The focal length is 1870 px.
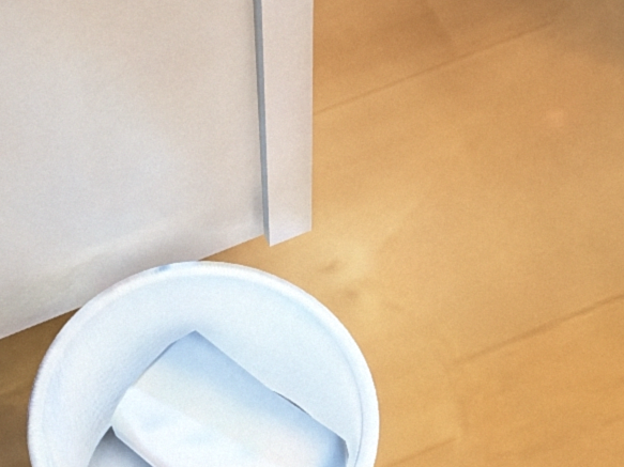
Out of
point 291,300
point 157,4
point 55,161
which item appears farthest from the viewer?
point 291,300

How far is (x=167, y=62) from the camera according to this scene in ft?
2.061

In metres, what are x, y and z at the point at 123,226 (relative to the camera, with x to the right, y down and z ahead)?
(-0.071, -0.003, 0.703)

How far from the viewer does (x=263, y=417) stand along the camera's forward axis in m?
0.713

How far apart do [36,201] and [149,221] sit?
0.058 metres

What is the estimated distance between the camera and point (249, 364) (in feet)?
2.509

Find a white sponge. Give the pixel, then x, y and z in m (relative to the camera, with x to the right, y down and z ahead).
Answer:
(195, 438), at (-0.045, 0.079, 0.716)

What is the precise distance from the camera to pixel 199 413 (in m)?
0.720

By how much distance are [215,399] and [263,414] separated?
2.1 centimetres

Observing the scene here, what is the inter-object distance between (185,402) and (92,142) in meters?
0.126

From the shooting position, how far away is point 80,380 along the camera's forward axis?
0.722 metres

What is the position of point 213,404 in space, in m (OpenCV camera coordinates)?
(-0.038, 0.066, 0.720)

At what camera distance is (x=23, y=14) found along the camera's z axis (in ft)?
1.882

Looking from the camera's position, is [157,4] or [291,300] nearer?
[157,4]

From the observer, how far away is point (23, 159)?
638mm

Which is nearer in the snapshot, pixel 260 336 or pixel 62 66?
pixel 62 66

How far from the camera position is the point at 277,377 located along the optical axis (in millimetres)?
764

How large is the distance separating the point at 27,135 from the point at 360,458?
167mm
